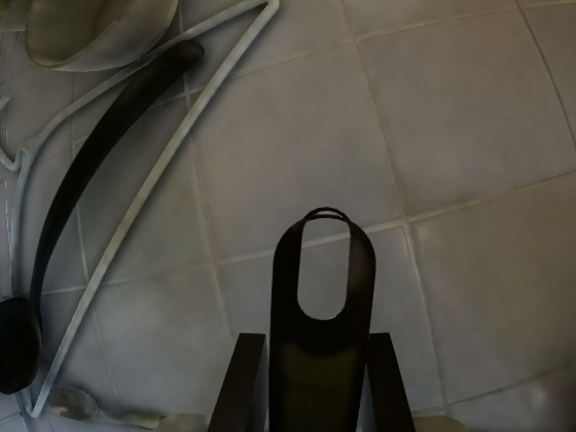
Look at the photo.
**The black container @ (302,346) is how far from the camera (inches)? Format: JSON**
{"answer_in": 3.1}

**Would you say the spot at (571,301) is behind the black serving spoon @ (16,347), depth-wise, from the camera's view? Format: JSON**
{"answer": false}

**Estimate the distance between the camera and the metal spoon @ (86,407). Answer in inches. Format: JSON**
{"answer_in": 9.2}

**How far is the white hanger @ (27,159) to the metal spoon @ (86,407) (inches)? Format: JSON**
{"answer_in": 8.3}

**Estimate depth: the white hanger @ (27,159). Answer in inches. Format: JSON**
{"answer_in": 10.0}

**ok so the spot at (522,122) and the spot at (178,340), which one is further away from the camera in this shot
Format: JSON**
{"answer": "spot at (178,340)"}

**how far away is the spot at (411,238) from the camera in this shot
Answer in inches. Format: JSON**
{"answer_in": 7.2}

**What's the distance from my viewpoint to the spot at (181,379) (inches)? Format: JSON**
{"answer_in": 8.4}

